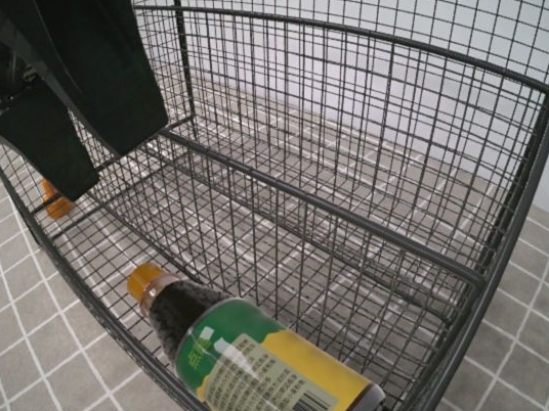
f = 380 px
The spot at (81, 191) appears at a camera distance of 193 millimetres.
From the viewpoint of this photo, the spot at (385, 179) is 395 millimetres away.
Depth comparison of the spot at (519, 326) and the black wire rack at (434, 387): the farther is the spot at (519, 326).
Comparing how far the spot at (486, 98) and the spot at (468, 330) are from the camera, the farther is the spot at (486, 98).
